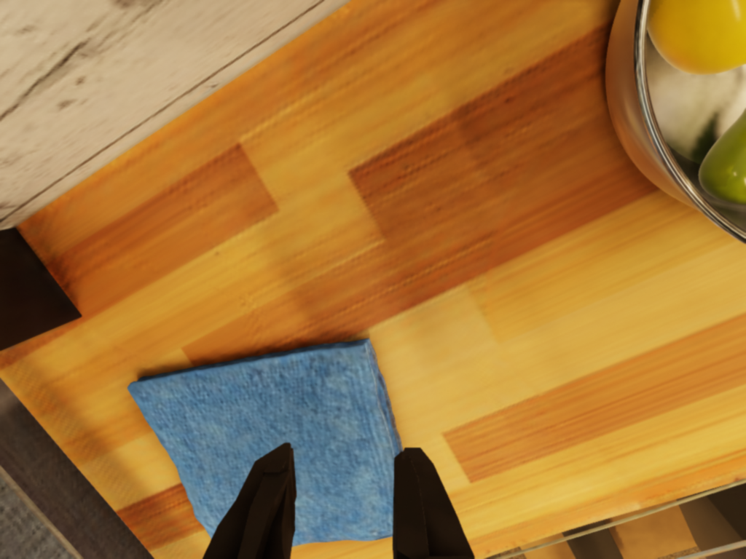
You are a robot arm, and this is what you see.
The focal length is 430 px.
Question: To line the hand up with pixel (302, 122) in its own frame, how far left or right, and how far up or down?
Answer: 1.7 cm left, 10.7 cm up

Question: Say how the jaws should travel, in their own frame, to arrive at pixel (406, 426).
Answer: 2.4 cm right, 2.1 cm down, 5.3 cm forward

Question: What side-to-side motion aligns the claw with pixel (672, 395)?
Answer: 13.2 cm right

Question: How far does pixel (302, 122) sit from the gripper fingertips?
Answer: 12.4 cm

